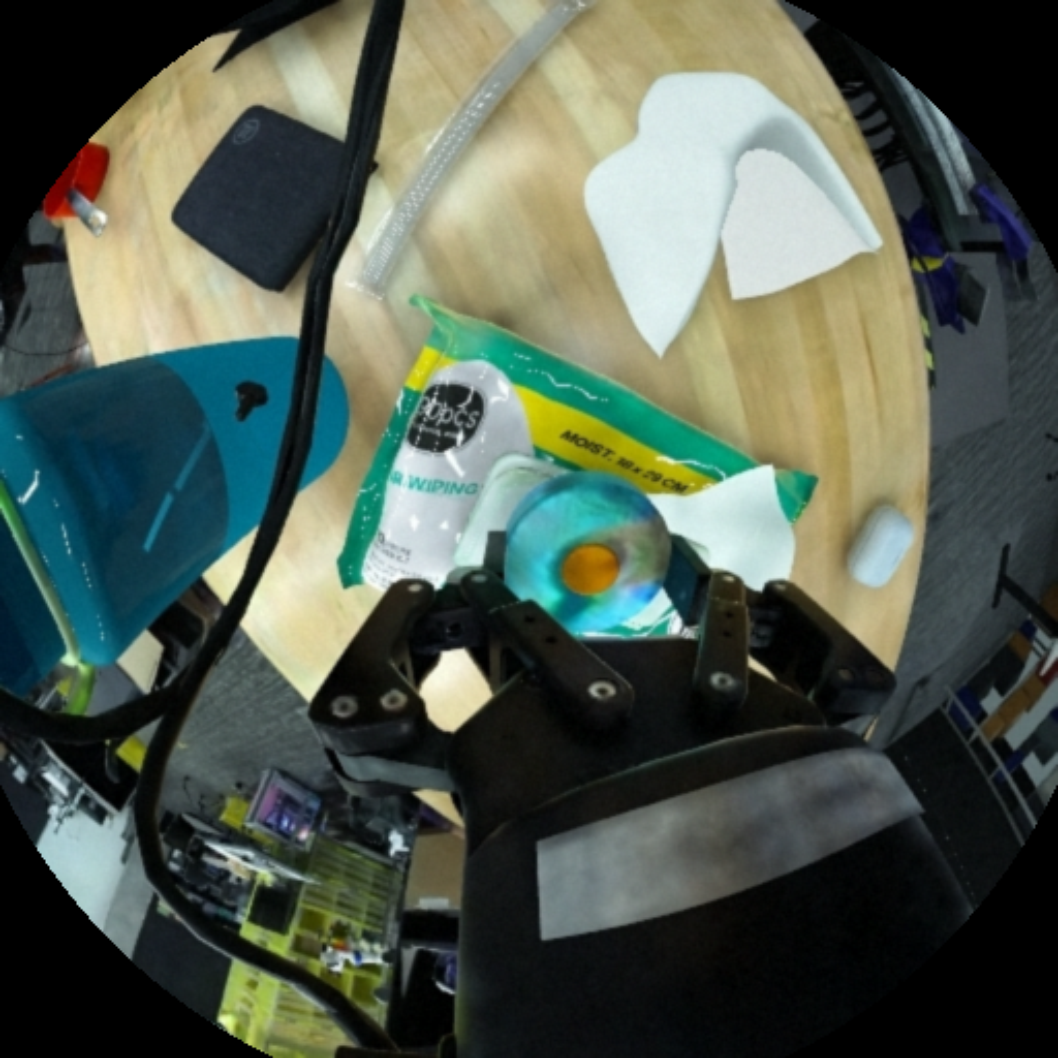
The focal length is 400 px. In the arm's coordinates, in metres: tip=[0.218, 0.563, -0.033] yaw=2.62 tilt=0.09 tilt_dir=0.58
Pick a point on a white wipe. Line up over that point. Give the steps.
White wipe: pixel (775, 166)
Going straight down, the gripper lands at: (582, 546)
Error right in the picture ≈ 0.108 m
Error up in the picture ≈ 0.214 m
Picture right, in the arm's axes = (cos(yaw), sin(yaw)) = (cos(2.62), sin(2.62)) = (-0.867, 0.498)
Picture up, in the arm's axes = (-sin(yaw), cos(yaw)) = (-0.498, -0.867)
Move = error right · picture right + error up · picture up = 0.108 · (-0.867, 0.498) + 0.214 · (-0.498, -0.867) = (-0.200, -0.132) m
New position = tip + move = (0.218, 0.563) + (-0.200, -0.132) = (0.018, 0.431) m
Length of the move = √((-0.200)² + (-0.132)²) = 0.240 m
Already lined up (within 0.02 m)? 0.240 ≥ 0.02, so no
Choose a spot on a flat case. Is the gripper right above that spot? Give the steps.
Flat case: pixel (273, 182)
Going straight down, the gripper lands at: (582, 546)
Error right in the picture ≈ -0.171 m
Error up in the picture ≈ 0.187 m
Picture right, in the arm's axes = (cos(yaw), sin(yaw)) = (cos(2.62), sin(2.62)) = (-0.867, 0.498)
Picture up, in the arm's axes = (-sin(yaw), cos(yaw)) = (-0.498, -0.867)
Move = error right · picture right + error up · picture up = -0.171 · (-0.867, 0.498) + 0.187 · (-0.498, -0.867) = (0.055, -0.247) m
New position = tip + move = (0.218, 0.563) + (0.055, -0.247) = (0.273, 0.316) m
Length of the move = √(0.055² + (-0.247)²) = 0.253 m
Lined up (within 0.02 m)? 0.253 ≥ 0.02, so no
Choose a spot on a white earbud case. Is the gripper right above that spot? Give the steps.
White earbud case: pixel (885, 530)
Going straight down, the gripper lands at: (582, 546)
Error right in the picture ≈ 0.230 m
Error up in the picture ≈ -0.001 m
Picture right, in the arm's axes = (cos(yaw), sin(yaw)) = (cos(2.62), sin(2.62)) = (-0.867, 0.498)
Picture up, in the arm's axes = (-sin(yaw), cos(yaw)) = (-0.498, -0.867)
Move = error right · picture right + error up · picture up = 0.230 · (-0.867, 0.498) + (-0.001) · (-0.498, -0.867) = (-0.199, 0.115) m
New position = tip + move = (0.218, 0.563) + (-0.199, 0.115) = (0.019, 0.678) m
Length of the move = √((-0.199)² + 0.115²) = 0.230 m
Lined up (within 0.02 m)? 0.230 ≥ 0.02, so no
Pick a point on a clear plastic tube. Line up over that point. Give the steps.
Clear plastic tube: pixel (401, 224)
Going straight down, the gripper lands at: (582, 546)
Error right in the picture ≈ -0.094 m
Error up in the picture ≈ 0.147 m
Picture right, in the arm's axes = (cos(yaw), sin(yaw)) = (cos(2.62), sin(2.62)) = (-0.867, 0.498)
Picture up, in the arm's axes = (-sin(yaw), cos(yaw)) = (-0.498, -0.867)
Move = error right · picture right + error up · picture up = -0.094 · (-0.867, 0.498) + 0.147 · (-0.498, -0.867) = (0.008, -0.174) m
New position = tip + move = (0.218, 0.563) + (0.008, -0.174) = (0.226, 0.389) m
Length of the move = √(0.008² + (-0.174)²) = 0.174 m
Already lined up (within 0.02 m)? 0.174 ≥ 0.02, so no
